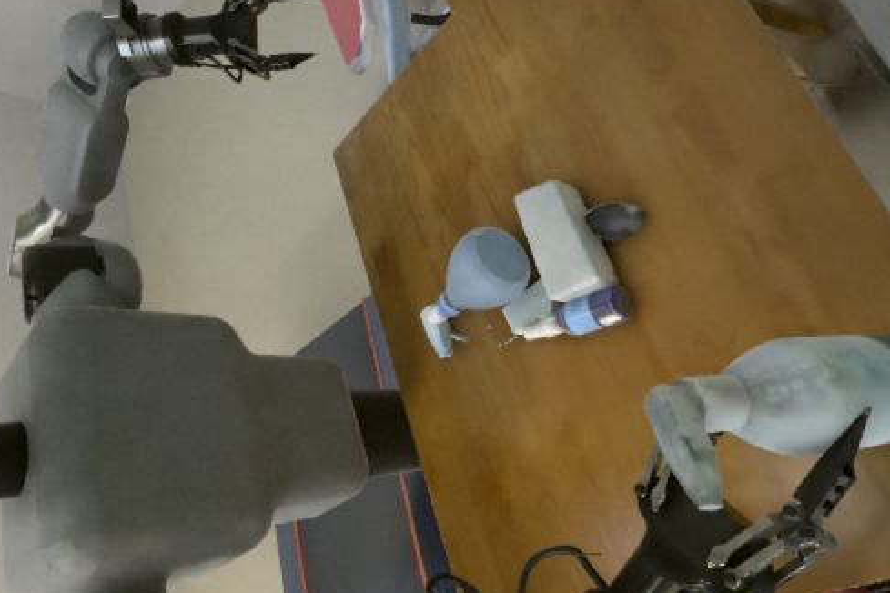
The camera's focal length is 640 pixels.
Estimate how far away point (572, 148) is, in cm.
72.9
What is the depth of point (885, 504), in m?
0.499
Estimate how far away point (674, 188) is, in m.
0.641
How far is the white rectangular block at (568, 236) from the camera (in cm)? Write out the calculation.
Real size ≈ 6.6 cm
Opposite edges: (531, 250), (590, 229)
Size in pixels = sqrt((590 - 531)^2 + (250 - 229)^2) = 63 px
Depth = focal length * real size / size in pixels = 640 * 6.6 / 63 = 67.0 cm
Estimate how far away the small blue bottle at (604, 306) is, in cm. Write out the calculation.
Real size ≈ 7.5 cm
Opposite edges: (559, 322), (629, 298)
Size in pixels = sqrt((629 - 559)^2 + (322 - 298)^2) = 74 px
Depth = focal length * real size / size in pixels = 640 * 7.5 / 74 = 64.9 cm
